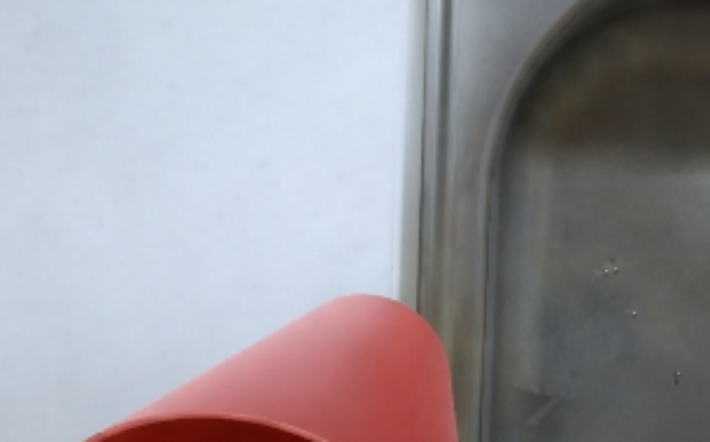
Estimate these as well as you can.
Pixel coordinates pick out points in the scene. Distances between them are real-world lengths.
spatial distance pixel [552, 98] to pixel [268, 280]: 24 cm
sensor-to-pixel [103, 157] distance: 36 cm
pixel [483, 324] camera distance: 37 cm
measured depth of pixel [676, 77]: 50 cm
